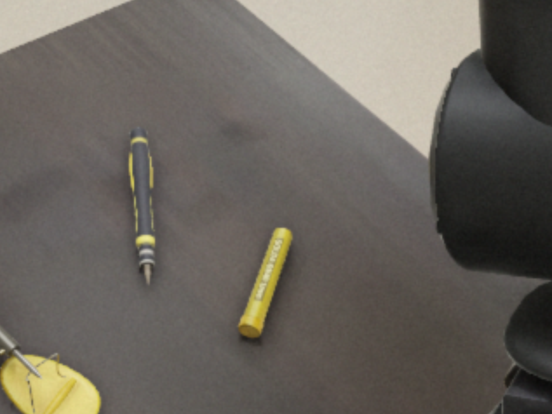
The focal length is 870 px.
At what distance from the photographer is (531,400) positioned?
279 mm

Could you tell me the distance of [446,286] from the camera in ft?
2.18

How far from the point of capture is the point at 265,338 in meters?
0.61

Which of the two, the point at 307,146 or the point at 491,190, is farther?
the point at 307,146

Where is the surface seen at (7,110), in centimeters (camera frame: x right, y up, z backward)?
(-20.9, 7.5, -69.1)

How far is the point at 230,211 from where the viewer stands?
0.67 meters

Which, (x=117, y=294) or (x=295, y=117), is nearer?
(x=117, y=294)

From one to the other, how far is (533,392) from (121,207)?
42.6 cm

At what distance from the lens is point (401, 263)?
2.199ft

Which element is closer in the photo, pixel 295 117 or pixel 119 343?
pixel 119 343

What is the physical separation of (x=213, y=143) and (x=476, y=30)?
1.54 m

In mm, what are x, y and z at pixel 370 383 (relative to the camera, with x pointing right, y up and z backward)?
(65, -123, -600)

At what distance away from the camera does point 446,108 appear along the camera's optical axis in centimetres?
27.2

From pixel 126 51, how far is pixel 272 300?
0.888 feet

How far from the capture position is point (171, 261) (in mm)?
632

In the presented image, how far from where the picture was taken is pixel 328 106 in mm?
763

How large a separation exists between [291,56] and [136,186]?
22.2cm
